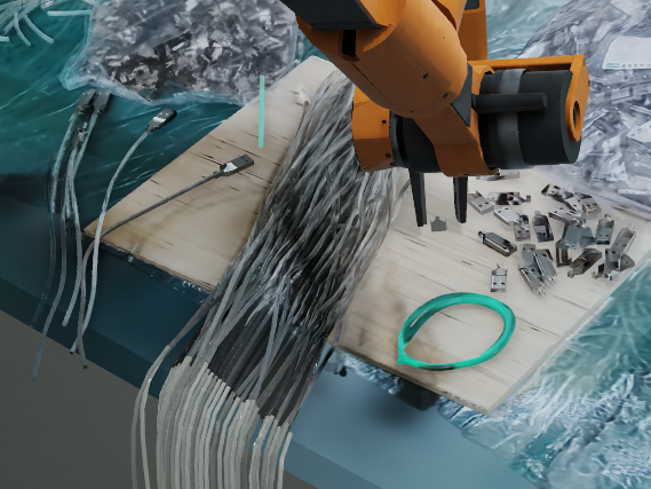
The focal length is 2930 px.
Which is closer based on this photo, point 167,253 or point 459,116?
point 459,116

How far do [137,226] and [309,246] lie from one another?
15.2 cm

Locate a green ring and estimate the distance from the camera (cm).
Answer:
(506, 333), 220.3 cm

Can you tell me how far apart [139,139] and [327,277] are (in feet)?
0.85

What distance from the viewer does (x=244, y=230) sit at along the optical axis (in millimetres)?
2337

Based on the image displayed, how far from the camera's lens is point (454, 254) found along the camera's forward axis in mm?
2295

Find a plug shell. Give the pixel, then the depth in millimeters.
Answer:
[547, 235], 2297 millimeters

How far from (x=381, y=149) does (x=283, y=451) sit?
1.153ft

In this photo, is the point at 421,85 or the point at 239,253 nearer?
the point at 421,85

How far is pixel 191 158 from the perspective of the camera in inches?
95.20

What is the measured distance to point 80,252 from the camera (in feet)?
7.63

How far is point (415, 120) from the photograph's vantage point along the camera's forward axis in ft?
5.90

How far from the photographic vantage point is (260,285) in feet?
7.34

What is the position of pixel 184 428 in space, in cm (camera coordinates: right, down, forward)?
(-10.4, 13.6, 216.5)

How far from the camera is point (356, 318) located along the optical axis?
2241mm

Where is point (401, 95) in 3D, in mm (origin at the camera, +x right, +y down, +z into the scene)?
(44, -87, 1703)

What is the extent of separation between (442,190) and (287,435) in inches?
12.34

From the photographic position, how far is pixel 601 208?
231.5 centimetres

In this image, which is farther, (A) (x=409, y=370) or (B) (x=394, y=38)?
(A) (x=409, y=370)
